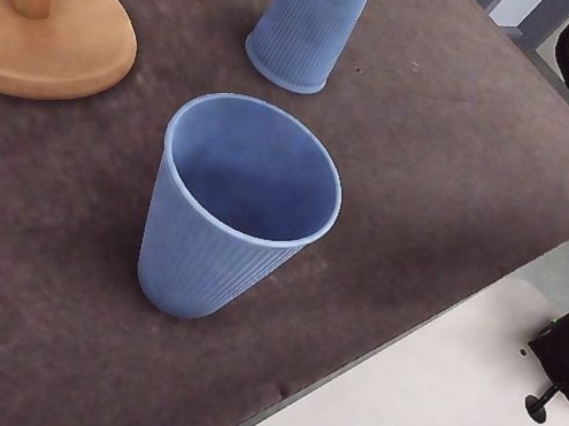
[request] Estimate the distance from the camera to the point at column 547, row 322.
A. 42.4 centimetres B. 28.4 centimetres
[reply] A
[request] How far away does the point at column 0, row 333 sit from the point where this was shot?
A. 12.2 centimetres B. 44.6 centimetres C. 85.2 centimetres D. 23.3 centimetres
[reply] D
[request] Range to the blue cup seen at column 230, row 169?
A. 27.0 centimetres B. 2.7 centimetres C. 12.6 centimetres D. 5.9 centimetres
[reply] A
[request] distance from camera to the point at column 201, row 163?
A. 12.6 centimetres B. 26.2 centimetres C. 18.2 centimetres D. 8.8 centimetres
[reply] B
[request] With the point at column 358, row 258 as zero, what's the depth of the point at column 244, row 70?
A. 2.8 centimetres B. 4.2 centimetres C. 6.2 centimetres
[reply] C
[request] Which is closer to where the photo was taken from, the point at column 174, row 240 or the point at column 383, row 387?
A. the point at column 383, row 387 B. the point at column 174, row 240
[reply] B
